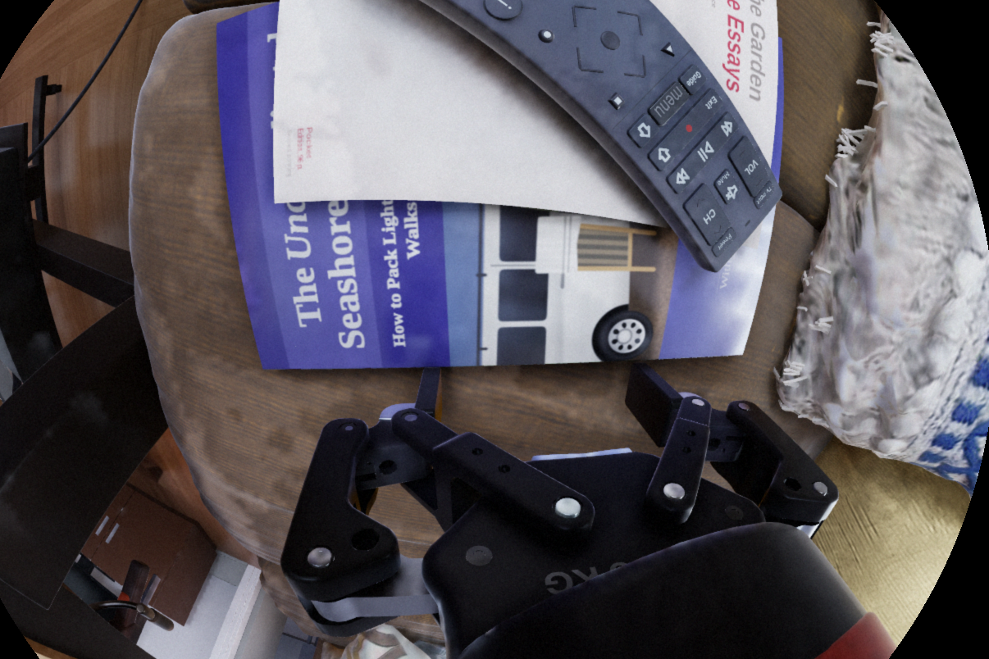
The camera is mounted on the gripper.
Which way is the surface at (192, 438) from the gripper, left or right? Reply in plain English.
My answer: left.
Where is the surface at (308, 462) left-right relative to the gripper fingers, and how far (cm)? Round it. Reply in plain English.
12cm left, roughly.
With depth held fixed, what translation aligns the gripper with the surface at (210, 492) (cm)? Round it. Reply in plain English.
Roughly 24cm left and 13cm down.
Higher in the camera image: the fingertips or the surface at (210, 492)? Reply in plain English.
The fingertips are higher in the camera image.
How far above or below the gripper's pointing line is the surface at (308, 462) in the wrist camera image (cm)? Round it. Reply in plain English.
You need 6cm down.
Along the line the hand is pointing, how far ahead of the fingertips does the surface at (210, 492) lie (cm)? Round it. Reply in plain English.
I'd say 3cm.
